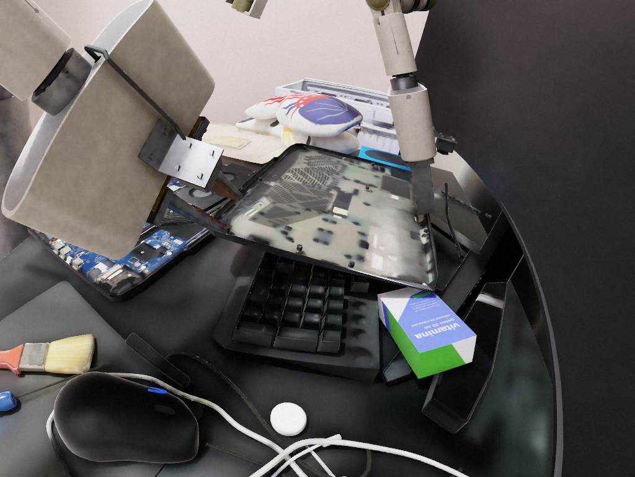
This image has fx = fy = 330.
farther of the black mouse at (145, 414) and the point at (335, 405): The point at (335, 405)
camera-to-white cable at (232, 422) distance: 22 cm
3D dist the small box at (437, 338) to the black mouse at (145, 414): 23 cm
